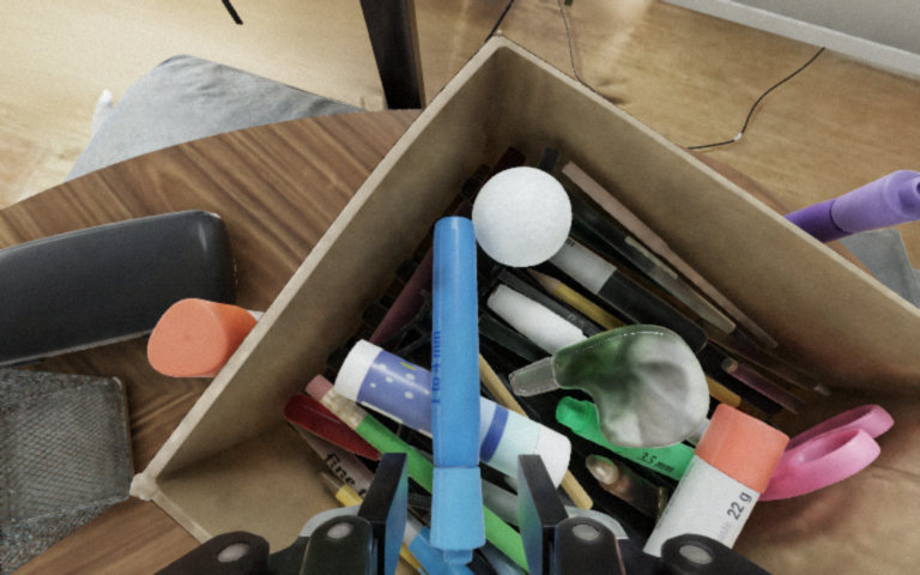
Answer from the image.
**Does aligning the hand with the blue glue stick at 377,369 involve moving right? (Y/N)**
N

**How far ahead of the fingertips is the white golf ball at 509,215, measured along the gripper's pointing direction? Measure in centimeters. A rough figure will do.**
3cm forward.

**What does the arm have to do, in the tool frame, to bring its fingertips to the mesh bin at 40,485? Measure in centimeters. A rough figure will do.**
Using the gripper's own axes, the move from the fingertips to the mesh bin at 40,485 is 23cm left, 5cm down and 10cm forward.

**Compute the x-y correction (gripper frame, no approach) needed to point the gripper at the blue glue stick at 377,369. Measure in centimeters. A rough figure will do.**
It's 3cm left and 3cm up in the gripper's frame.

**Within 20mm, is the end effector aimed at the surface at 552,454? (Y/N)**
N

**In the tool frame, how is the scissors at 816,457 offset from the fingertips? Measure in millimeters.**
Go 147mm right, 10mm down and 44mm forward.

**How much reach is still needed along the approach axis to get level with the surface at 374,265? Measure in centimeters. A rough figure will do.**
Looks like 7cm.

